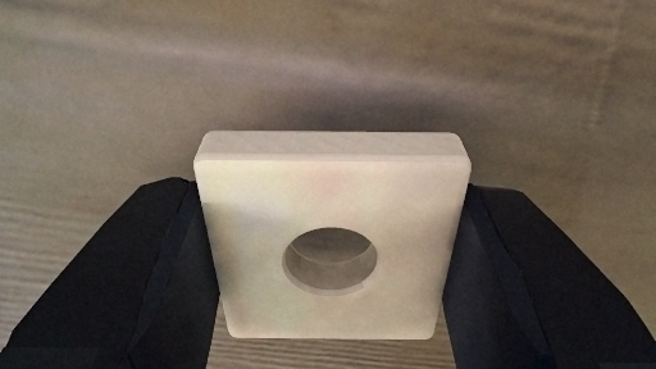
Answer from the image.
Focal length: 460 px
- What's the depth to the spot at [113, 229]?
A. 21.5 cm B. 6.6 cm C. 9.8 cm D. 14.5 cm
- B
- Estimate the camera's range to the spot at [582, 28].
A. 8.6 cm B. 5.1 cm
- A
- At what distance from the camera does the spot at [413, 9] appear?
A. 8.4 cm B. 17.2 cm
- A
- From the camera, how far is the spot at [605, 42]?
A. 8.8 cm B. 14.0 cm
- A
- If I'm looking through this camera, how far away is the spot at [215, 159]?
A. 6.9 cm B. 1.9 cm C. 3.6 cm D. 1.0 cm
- A
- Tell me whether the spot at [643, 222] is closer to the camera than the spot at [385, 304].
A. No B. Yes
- A
